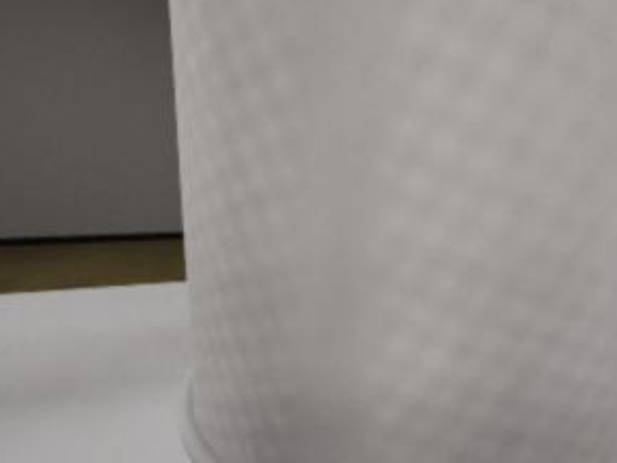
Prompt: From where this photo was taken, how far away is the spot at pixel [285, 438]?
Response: 4.1 centimeters.

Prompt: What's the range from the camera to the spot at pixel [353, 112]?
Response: 3.6 centimeters.

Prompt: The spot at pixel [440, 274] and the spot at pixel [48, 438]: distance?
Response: 29.3 centimeters.

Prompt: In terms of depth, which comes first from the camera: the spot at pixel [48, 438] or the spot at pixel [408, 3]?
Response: The spot at pixel [408, 3].

